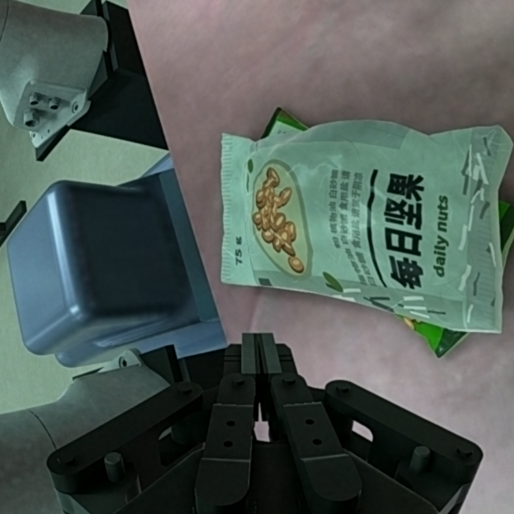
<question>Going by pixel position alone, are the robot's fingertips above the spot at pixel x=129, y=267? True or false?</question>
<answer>False.</answer>
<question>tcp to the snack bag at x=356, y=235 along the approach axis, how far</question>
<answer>Still 5.3cm.</answer>
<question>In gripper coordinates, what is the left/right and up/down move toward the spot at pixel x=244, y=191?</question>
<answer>To center the spot at pixel x=244, y=191 on the tool axis, the gripper moves 0.2cm to the left and 5.4cm up.</answer>
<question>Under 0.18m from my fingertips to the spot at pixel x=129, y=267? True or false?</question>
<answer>False.</answer>
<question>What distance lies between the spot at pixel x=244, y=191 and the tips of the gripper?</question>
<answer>The spot at pixel x=244, y=191 is 14.5cm away.</answer>
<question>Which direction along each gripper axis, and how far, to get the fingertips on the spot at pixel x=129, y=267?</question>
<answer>The gripper should go 14.8cm to the left, 7.6cm down and 37.6cm forward.</answer>
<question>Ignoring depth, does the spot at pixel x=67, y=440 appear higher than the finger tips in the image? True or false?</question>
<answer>False.</answer>
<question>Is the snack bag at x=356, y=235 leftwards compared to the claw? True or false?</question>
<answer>False.</answer>
